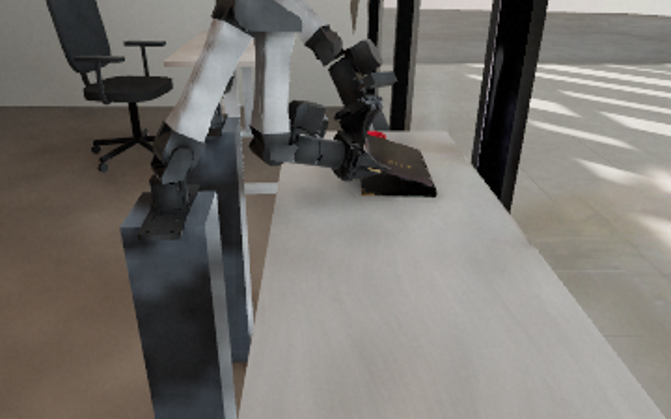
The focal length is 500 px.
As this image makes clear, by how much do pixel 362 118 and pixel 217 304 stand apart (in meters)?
0.52

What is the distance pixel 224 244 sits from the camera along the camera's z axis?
1421 mm

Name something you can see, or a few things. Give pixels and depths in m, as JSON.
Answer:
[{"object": "black folder", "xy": [399, 161], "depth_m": 1.098}]

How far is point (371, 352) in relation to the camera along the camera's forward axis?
0.62 meters

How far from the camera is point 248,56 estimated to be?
246.7cm

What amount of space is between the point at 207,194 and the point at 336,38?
1.591ft

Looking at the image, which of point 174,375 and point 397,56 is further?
point 397,56

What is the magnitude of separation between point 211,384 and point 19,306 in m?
1.27

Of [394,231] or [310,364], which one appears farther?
[394,231]

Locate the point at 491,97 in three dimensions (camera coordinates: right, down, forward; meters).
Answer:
(0.350, -0.253, 1.132)

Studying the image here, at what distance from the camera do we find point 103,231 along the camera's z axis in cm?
235.3

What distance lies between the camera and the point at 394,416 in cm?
54.0

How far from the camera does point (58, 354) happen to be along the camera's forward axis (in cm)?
163.0

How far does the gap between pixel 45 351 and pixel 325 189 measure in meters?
1.22

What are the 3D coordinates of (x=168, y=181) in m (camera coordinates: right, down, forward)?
(-0.278, -0.047, 0.820)

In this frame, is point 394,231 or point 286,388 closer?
point 286,388

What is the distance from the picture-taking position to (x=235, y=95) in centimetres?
250.9

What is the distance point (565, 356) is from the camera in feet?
2.06
